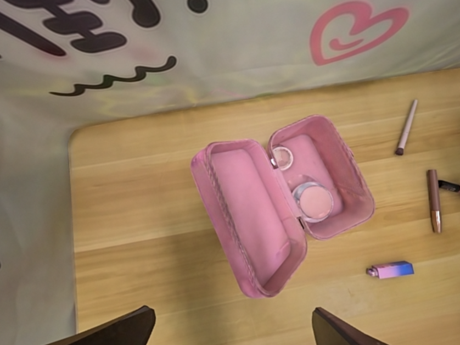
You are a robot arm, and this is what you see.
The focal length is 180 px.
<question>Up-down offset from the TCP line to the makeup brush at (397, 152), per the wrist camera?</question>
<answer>Up: 16 mm.</answer>
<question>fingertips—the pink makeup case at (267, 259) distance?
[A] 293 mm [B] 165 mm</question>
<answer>[B]</answer>
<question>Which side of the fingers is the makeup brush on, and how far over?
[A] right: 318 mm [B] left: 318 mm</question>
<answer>[A]</answer>
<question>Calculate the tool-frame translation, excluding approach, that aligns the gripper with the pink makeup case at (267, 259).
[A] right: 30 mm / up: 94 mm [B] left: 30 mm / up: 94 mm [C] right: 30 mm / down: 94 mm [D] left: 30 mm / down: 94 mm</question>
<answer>[C]</answer>
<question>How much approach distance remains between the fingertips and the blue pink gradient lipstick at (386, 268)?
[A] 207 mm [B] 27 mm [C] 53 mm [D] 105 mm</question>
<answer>[A]</answer>
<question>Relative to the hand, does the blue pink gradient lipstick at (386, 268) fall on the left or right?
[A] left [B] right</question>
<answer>[B]</answer>
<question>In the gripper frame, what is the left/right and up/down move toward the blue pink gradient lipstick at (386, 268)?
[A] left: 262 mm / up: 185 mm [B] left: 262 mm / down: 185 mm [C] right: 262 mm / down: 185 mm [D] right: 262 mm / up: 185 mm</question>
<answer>[C]</answer>
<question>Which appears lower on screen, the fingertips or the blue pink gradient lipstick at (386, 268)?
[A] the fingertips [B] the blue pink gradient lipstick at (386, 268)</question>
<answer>[A]</answer>
